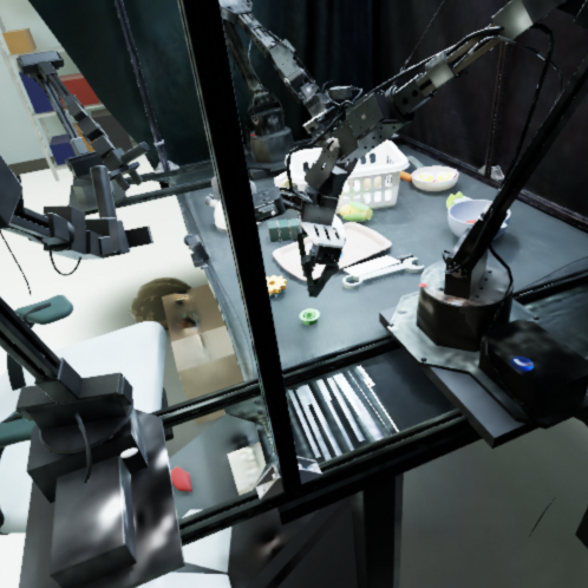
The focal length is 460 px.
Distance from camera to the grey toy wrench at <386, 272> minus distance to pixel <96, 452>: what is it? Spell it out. three hundred forty-nine millimetres
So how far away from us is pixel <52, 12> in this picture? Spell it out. one thousand two hundred fifty-one millimetres
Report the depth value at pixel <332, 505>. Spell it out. six hundred ninety-five millimetres
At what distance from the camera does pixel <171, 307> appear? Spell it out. one thousand seven hundred ninety-six millimetres
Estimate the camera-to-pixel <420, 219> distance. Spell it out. one thousand forty-six millimetres
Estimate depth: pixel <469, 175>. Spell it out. one thousand two hundred thirteen millimetres
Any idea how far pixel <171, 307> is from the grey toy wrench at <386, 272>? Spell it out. one thousand one hundred thirty-nine millimetres
